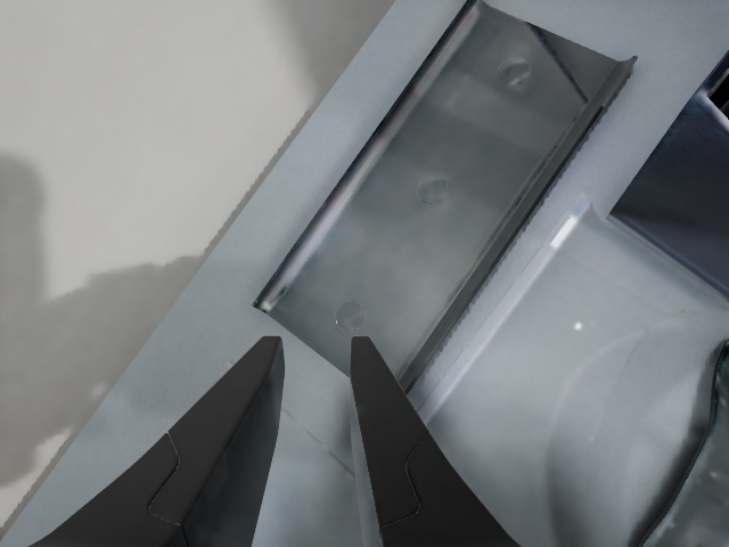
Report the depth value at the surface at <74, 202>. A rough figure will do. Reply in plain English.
Estimated at 0.15 metres.
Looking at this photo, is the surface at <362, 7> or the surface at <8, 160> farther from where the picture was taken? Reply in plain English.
The surface at <362, 7> lies farther out.
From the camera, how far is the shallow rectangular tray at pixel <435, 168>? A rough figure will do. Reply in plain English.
0.20 metres, roughly.
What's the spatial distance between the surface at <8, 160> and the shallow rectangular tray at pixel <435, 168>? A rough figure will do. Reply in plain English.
approx 0.14 metres
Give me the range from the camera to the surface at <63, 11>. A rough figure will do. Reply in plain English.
Looks like 0.12 metres.
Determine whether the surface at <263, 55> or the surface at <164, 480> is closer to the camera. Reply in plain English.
The surface at <164, 480>.
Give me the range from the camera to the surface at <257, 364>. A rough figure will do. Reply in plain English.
Close to 0.10 metres.
